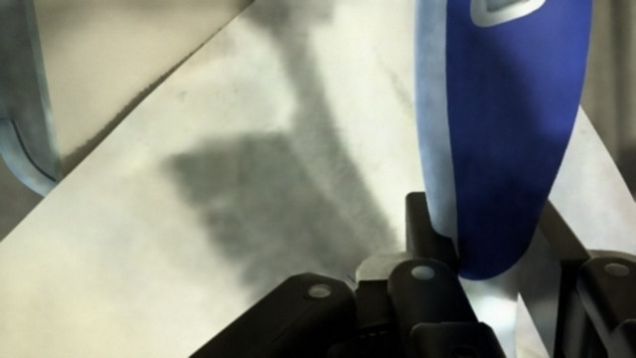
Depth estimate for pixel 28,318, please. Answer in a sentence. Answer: Pixel 28,318 lies at roughly 31.0 cm from the camera.
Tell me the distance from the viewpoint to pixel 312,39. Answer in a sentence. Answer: The estimated depth of pixel 312,39 from the camera is 29.5 cm.
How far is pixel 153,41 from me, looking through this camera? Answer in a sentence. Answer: The distance from the camera to pixel 153,41 is 29.6 cm.
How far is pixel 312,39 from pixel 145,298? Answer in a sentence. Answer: The distance from pixel 312,39 to pixel 145,298 is 13.6 cm.
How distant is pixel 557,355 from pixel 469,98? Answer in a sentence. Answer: As the crow flies, pixel 469,98 to pixel 557,355 is 5.5 cm.
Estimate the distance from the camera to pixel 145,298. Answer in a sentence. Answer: The camera's distance to pixel 145,298 comes out to 31.5 cm.
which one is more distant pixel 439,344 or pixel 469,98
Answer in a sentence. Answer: Of the two, pixel 439,344 and pixel 469,98, the farther is pixel 469,98.
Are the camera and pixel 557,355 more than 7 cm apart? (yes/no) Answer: yes
